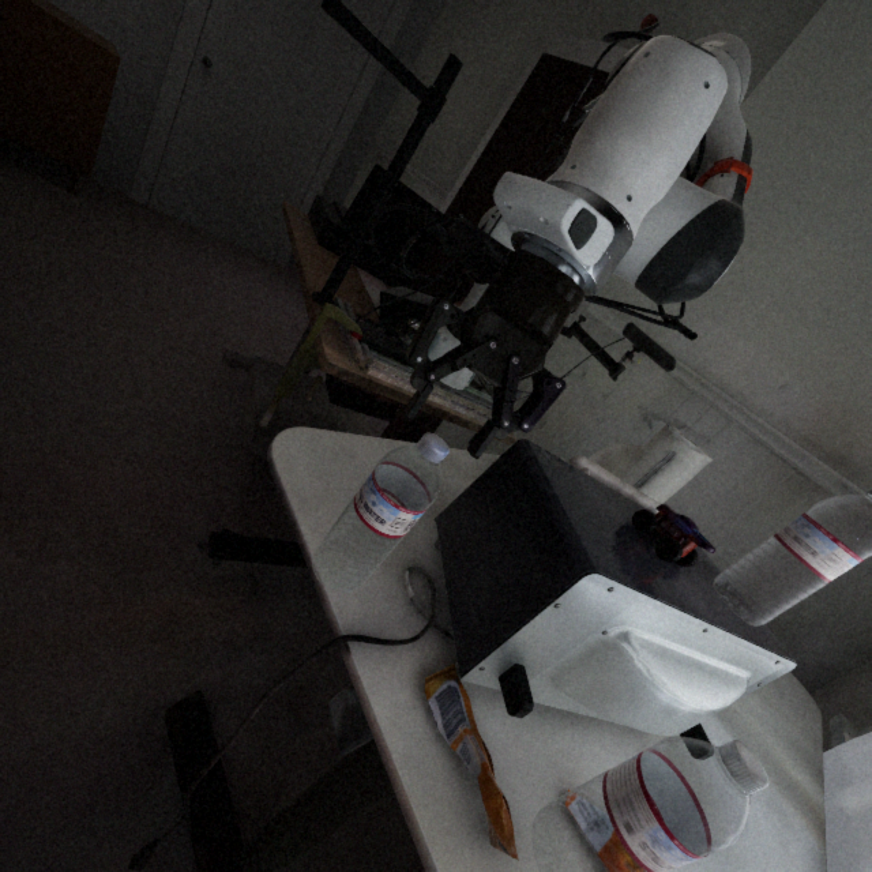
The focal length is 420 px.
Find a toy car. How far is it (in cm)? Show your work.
Location: (676, 537)
Edges: (655, 548), (690, 519)
Apparent size = √((690 − 655)² + (548 − 519)²) = 45 px
Real size ≈ 5.0 cm
Distance = focal length × real size ÷ apparent size = 420 × 5.0 ÷ 45 = 46.7 cm
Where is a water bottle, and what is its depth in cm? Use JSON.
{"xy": [669, 812], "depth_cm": 29.0}
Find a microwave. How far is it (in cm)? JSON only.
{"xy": [522, 566], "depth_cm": 41.2}
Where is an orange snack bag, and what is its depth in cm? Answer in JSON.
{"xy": [461, 718], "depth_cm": 39.2}
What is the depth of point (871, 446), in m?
1.34
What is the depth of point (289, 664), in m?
1.12
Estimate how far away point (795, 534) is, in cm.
45.9
